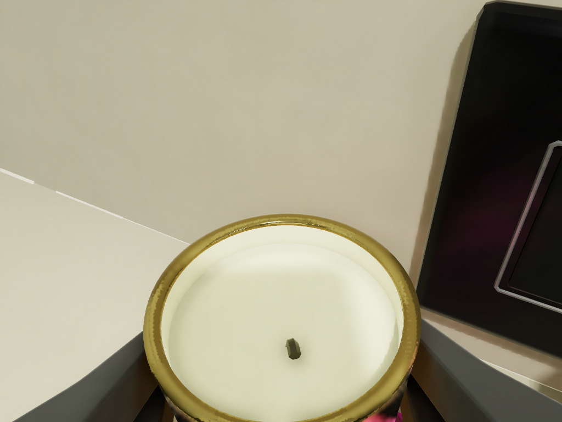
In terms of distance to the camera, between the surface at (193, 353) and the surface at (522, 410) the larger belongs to the surface at (193, 353).
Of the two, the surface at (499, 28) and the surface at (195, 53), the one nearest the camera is the surface at (499, 28).
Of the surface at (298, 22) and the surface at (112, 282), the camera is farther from the surface at (112, 282).
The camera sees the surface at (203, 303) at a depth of 10.5 centimeters.
